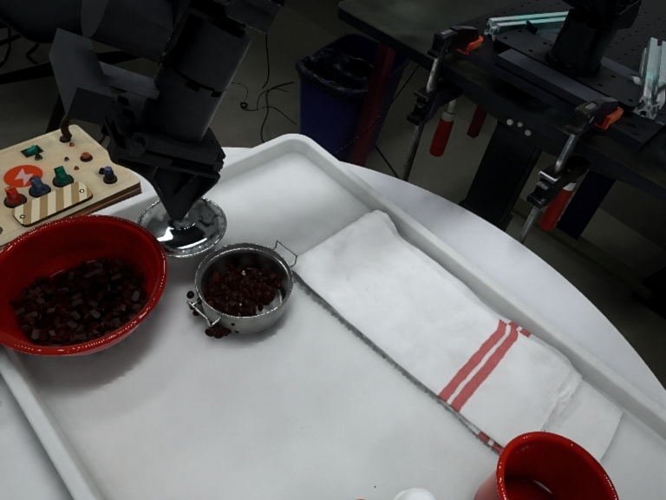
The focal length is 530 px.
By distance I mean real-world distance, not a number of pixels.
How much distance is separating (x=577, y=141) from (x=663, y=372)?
3.971ft

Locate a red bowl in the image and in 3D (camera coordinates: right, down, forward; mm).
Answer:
[72,268], at (-272, 19, 552)

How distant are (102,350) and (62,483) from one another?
4.82 inches

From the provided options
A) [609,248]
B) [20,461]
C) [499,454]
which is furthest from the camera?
[609,248]

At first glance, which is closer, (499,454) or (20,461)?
(20,461)

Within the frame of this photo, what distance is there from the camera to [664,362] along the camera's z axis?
1534 millimetres

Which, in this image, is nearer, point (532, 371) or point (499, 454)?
point (499, 454)

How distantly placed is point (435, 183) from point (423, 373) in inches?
59.65

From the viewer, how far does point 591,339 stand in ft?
1.974

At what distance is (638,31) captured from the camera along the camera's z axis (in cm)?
83.3

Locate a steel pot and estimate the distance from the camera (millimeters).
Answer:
(241, 251), 572 millimeters

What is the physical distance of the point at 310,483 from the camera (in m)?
0.446

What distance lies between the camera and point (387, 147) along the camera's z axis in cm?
207.7

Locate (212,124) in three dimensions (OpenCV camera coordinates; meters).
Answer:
(-0.459, -0.479, 2.021)

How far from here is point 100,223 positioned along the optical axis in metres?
0.543

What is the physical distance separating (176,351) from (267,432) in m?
0.122

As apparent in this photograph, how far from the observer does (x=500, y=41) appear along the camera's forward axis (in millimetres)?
700

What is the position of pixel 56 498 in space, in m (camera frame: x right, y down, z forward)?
(-0.218, 0.196, 0.417)

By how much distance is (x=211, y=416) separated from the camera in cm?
47.6
